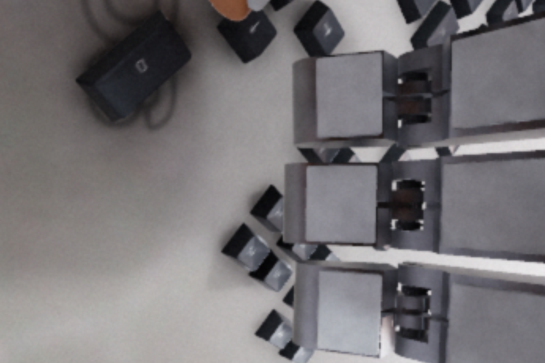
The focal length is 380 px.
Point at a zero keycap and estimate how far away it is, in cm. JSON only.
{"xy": [117, 71], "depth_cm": 11.9}
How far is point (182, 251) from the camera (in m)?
0.16
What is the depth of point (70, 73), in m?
0.12
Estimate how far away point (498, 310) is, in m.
0.11
